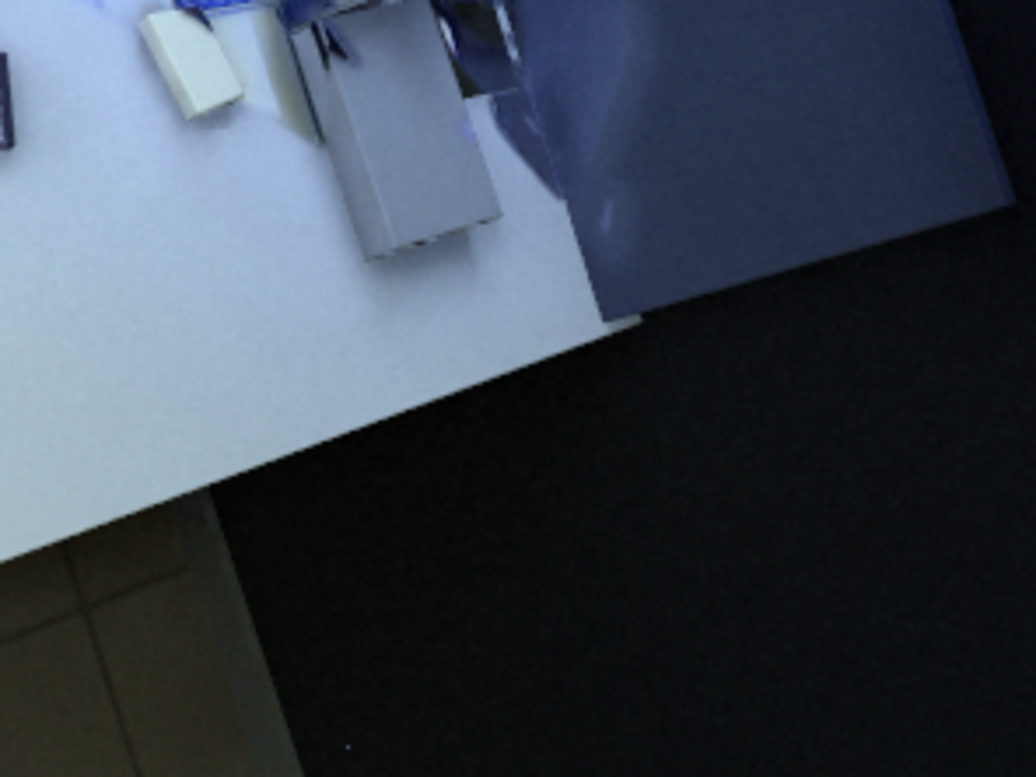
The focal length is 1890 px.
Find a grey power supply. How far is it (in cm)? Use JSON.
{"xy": [390, 85], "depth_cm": 112.0}
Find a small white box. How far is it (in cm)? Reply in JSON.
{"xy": [190, 78], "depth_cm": 107.3}
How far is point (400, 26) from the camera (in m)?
1.134
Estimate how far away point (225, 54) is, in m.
1.090
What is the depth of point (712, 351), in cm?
117.9
